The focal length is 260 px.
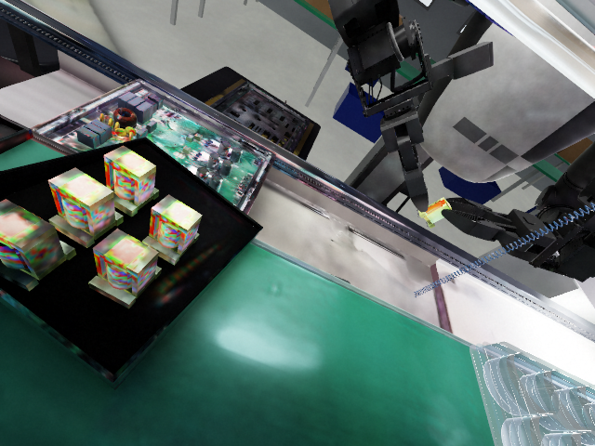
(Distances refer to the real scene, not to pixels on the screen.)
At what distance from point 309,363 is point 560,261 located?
53.3cm

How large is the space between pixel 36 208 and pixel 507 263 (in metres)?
1.573

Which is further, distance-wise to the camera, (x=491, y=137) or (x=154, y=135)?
(x=154, y=135)

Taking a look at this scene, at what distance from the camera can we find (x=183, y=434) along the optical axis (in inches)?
6.88

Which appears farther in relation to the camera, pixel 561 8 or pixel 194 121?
pixel 194 121

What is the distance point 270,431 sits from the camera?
19.7 cm

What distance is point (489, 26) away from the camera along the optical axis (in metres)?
0.402

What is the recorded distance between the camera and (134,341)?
0.189 m

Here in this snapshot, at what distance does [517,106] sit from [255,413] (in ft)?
1.842

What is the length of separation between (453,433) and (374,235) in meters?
0.657

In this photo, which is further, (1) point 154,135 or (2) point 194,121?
(2) point 194,121

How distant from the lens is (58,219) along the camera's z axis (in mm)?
201

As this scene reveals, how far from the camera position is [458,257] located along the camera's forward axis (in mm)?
865

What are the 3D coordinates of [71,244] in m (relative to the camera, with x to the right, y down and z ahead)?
(-0.180, 0.017, 0.207)

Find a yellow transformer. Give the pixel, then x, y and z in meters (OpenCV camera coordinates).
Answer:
(431, 213), at (0.246, -0.018, 0.476)

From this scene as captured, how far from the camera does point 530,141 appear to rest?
457mm

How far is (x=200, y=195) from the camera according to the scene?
0.960 ft

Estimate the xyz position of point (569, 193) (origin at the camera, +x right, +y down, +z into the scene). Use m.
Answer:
(0.699, -0.075, 0.668)

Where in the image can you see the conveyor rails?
(51,28)
